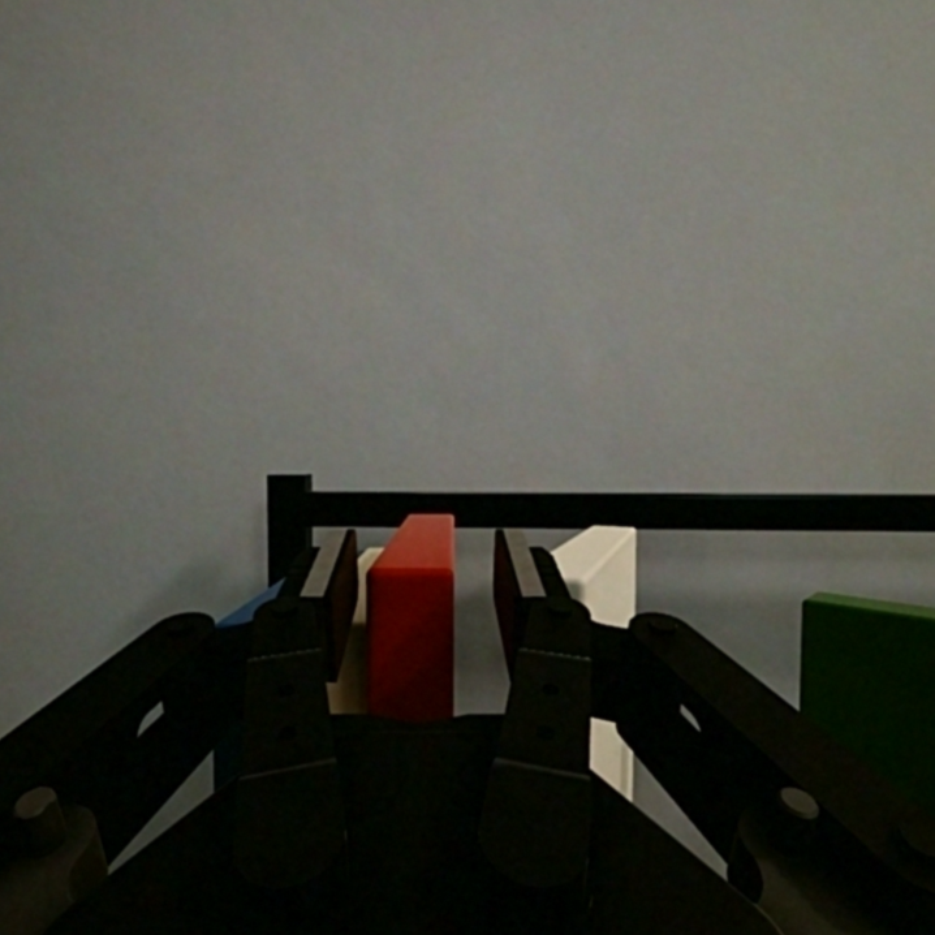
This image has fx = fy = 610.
Give the two-axis move, ignoring depth, that centers the gripper on the surface at <63, 133>. Use a full sentence.
Centering the claw on the surface at <63, 133> means moving it 0.240 metres to the left and 0.152 metres up.
What lateral and vertical jog brings the TCP onto the line toward the surface at <650, 160>? Use a full sentence.
Aiming the tool tip at the surface at <650, 160> without moving forward requires 0.134 metres to the right and 0.132 metres up.
Measure how far the surface at <237, 516> is from the gripper's fingertips. Use a full sentence.
The Euclidean distance from the gripper fingertips to the surface at <237, 516> is 0.269 metres.
Tell me the along-axis distance from the gripper's tips to the surface at <650, 160>. Use a full sentence.
For the fingertips to be even with the surface at <650, 160>, the arm must advance 0.274 metres.
